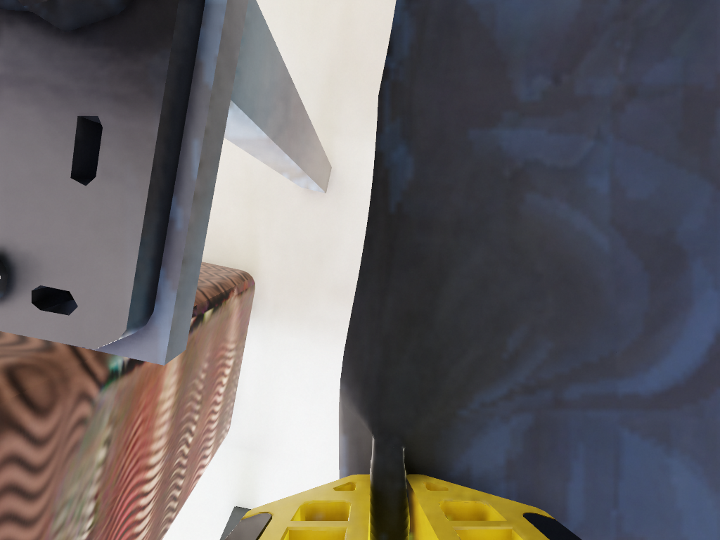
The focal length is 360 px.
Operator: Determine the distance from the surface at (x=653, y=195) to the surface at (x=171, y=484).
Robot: 465 millimetres
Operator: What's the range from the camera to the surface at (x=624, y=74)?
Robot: Looks like 105 millimetres.
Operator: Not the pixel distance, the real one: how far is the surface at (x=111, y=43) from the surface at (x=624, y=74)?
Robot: I get 133 millimetres.
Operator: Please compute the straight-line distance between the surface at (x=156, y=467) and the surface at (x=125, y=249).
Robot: Roughly 337 millimetres in a straight line.
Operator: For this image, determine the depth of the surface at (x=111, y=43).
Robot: Looks like 75 millimetres.
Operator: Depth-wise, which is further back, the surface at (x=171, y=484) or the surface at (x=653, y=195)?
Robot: That would be the surface at (x=171, y=484).
